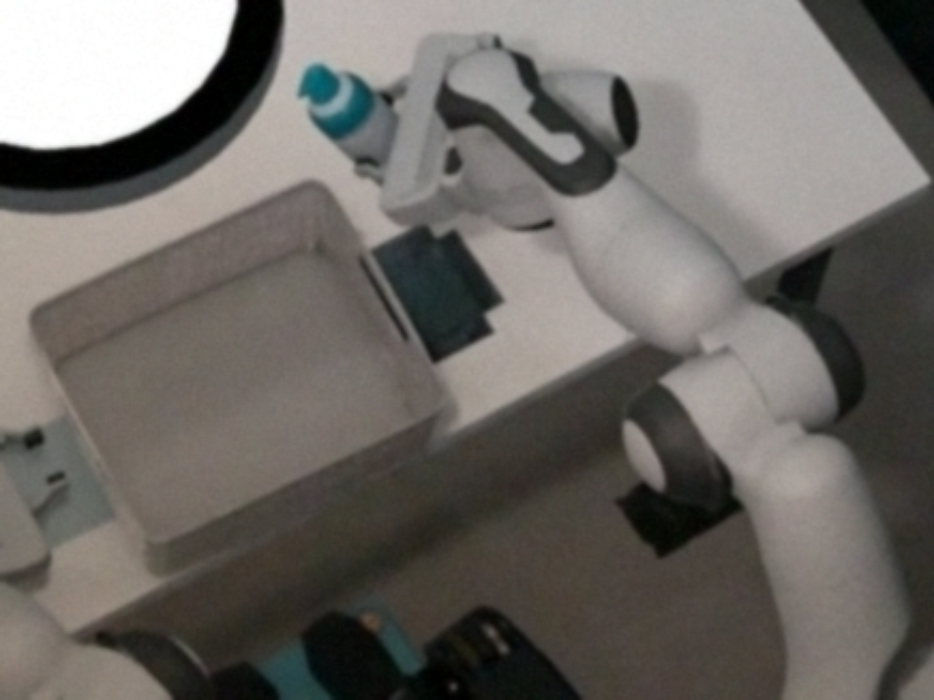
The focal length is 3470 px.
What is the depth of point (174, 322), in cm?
355.3
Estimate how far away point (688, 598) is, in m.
4.25
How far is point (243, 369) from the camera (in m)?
3.53
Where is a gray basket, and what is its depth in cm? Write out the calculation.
Pixel: (268, 388)
Opposite edges: (173, 238), (309, 511)
Apparent size = sqrt((309 - 173)^2 + (511 - 238)^2) = 305 px
Actual size ≈ 30.7 cm
Depth = focal length * actual size / apparent size = 3470 * 30.7 / 305 = 349.3 cm
